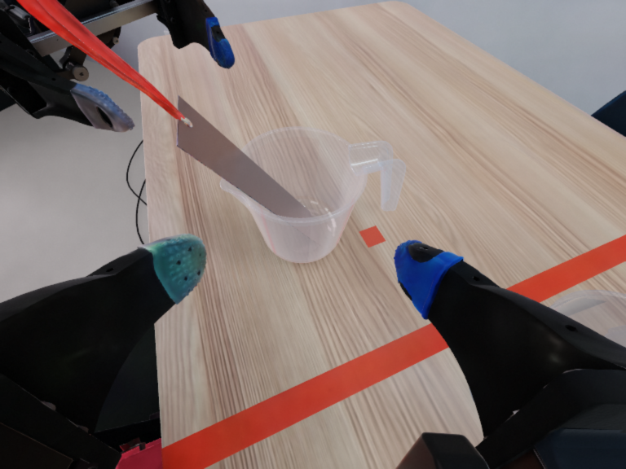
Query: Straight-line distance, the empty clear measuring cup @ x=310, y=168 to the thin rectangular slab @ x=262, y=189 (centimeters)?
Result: Looks like 6.8 cm.
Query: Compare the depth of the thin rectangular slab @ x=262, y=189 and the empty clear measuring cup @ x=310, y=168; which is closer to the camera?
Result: It looks like the thin rectangular slab is nearer.
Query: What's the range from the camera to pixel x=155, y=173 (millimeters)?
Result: 284 mm.
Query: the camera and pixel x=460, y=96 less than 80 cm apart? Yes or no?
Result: yes
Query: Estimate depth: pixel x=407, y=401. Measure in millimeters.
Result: Roughly 172 mm.
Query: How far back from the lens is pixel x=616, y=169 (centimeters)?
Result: Its depth is about 29.2 cm.
